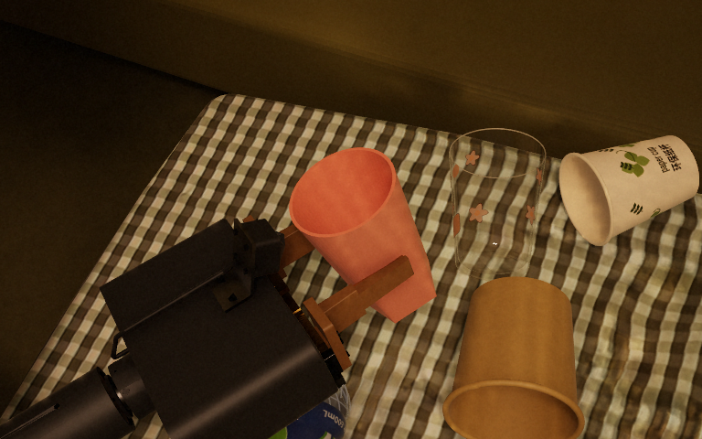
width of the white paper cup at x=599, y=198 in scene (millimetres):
60
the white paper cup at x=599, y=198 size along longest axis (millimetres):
101
